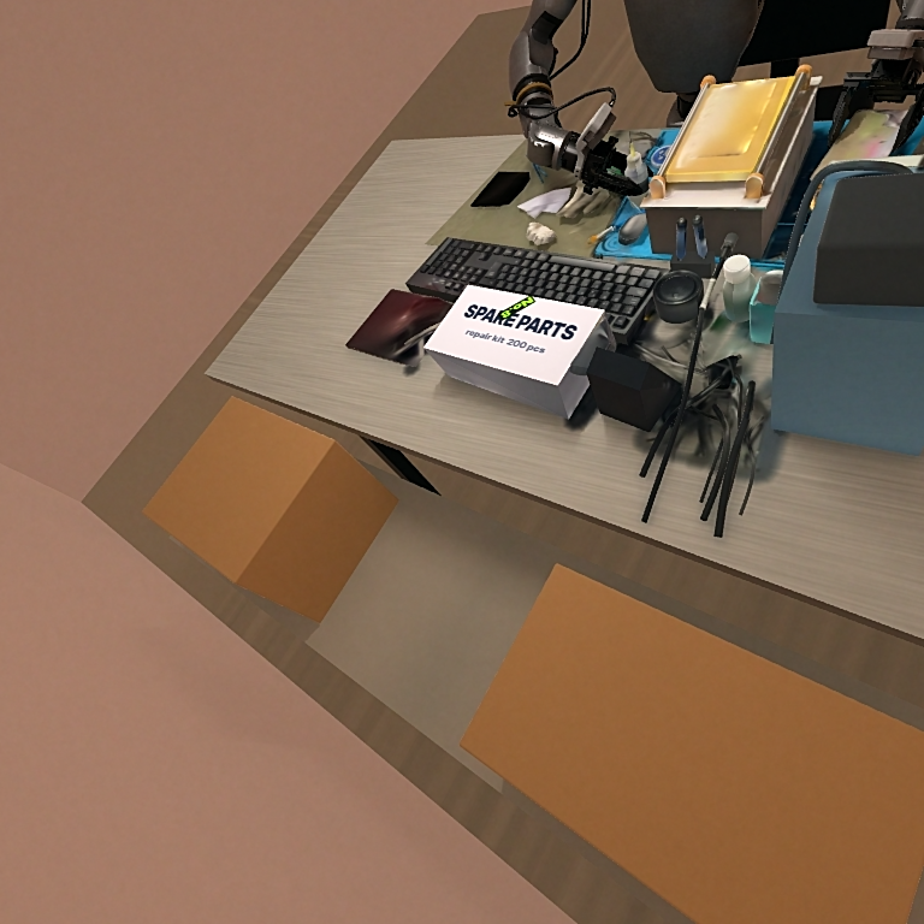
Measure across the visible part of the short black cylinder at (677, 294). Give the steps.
Real span ≈ 7.4 cm
Edge pixels: (677, 271), (677, 323)
Span in pixels = 323 - 271 = 52 px
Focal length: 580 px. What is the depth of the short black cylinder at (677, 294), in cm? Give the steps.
Distance from the camera = focal length · real span / span in pixels = 580 · 7.4 / 52 = 82.5 cm
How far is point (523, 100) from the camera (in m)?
0.969
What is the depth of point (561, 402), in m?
0.772
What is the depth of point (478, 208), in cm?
113.1
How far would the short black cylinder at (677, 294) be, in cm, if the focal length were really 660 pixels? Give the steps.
Distance from the camera = focal length · real span / span in pixels = 660 · 7.4 / 52 = 93.9 cm
